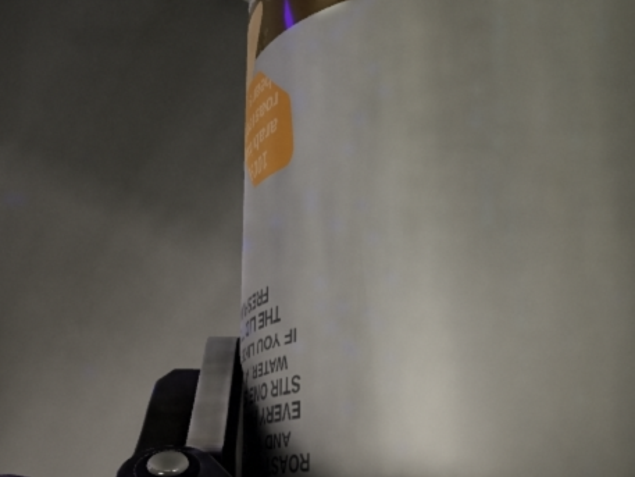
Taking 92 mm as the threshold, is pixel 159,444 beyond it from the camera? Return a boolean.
true
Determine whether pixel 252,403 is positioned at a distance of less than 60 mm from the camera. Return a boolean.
false
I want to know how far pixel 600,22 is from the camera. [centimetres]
Depth: 13.1 cm.
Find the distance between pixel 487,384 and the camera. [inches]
Roughly 4.5 in.
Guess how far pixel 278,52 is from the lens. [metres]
Roughly 0.145 m from the viewpoint.
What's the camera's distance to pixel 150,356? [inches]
Approximately 17.7 in.
